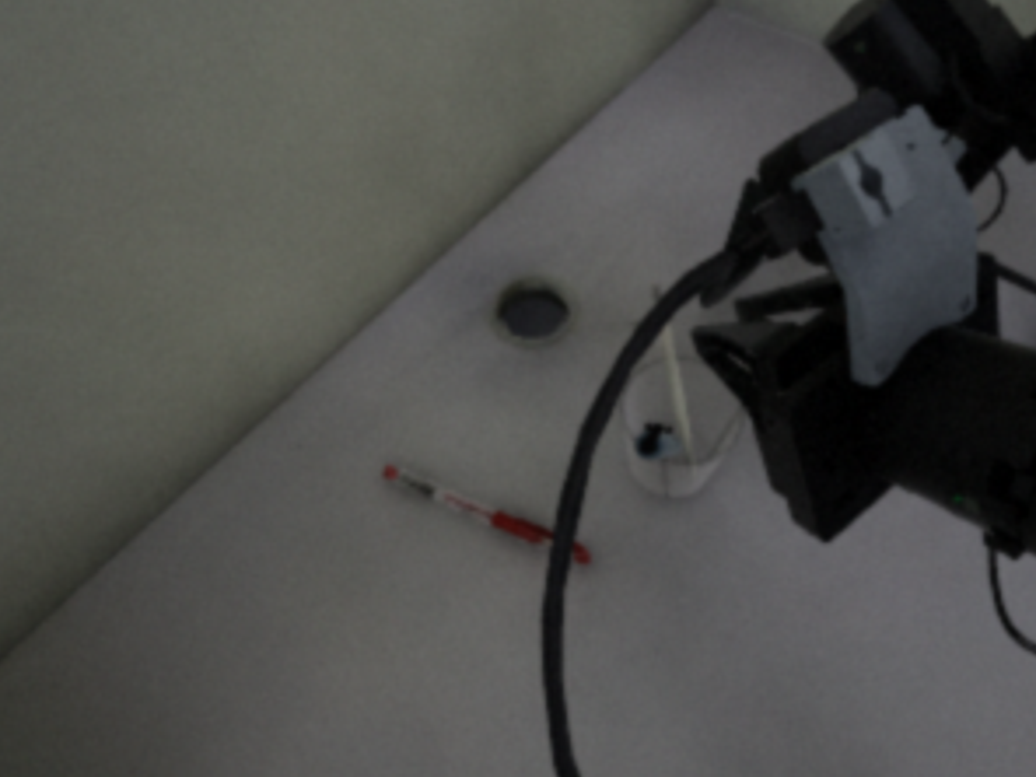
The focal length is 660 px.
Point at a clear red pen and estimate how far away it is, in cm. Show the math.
Position in the image: (453, 498)
Opposite edges: (385, 471), (517, 527)
Span in pixels = sqrt((517 - 385)^2 + (527 - 471)^2) = 143 px
Physical span ≈ 9.8 cm
Depth = focal length * physical span / span in pixels = 660 * 9.8 / 143 = 45.2 cm
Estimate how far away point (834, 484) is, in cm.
22.6
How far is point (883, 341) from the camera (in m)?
0.20
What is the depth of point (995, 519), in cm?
18.5
